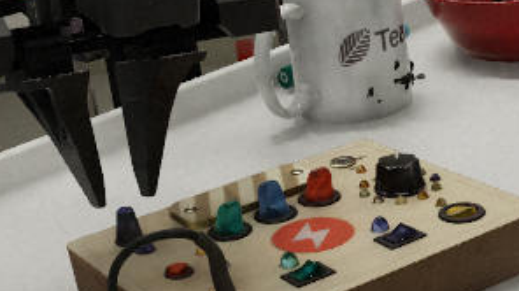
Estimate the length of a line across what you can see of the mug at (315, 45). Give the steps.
Physical size ≈ 10.7 cm
Edges: (254, 54), (404, 34)
Apparent size = √((404 - 254)² + (54 - 34)²) = 151 px
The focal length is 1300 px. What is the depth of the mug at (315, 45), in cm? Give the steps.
Distance = focal length × physical size / apparent size = 1300 × 10.7 / 151 = 92.1 cm
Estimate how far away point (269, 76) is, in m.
0.87
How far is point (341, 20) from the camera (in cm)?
86.7
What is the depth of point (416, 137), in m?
0.84
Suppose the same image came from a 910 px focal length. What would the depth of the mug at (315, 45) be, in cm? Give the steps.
Distance = focal length × physical size / apparent size = 910 × 10.7 / 151 = 64.5 cm
